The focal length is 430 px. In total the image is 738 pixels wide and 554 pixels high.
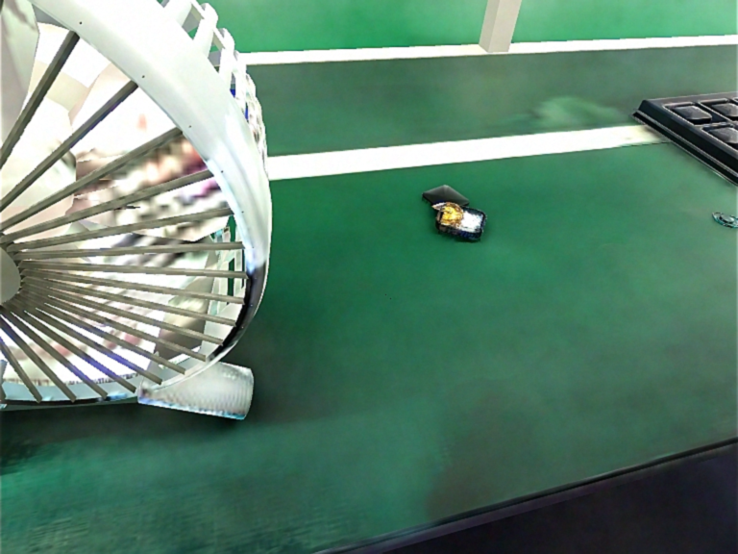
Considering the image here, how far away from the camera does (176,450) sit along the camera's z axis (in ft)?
0.852

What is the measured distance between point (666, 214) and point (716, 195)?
0.282 ft

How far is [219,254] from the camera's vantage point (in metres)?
0.299

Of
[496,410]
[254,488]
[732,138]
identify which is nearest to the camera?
[254,488]

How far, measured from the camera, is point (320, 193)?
0.450 m

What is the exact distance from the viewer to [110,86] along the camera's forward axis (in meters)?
0.204

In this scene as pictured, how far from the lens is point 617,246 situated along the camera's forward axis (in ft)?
1.355

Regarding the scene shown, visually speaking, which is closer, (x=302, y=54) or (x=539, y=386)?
(x=539, y=386)

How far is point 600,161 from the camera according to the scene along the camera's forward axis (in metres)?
0.524

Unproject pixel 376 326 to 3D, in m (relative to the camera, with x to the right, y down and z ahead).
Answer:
(0.006, 0.038, 0.332)

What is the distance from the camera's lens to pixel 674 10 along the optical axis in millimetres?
1046

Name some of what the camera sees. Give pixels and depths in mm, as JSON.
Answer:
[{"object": "black tray", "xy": [714, 150], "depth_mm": 518}]

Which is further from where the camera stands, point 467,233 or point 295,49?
point 295,49

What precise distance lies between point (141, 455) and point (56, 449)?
51mm

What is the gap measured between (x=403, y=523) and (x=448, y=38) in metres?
0.829

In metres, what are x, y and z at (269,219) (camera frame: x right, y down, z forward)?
(-0.046, -0.026, 0.200)

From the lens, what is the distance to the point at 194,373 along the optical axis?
0.792ft

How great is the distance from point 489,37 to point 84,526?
0.840 metres
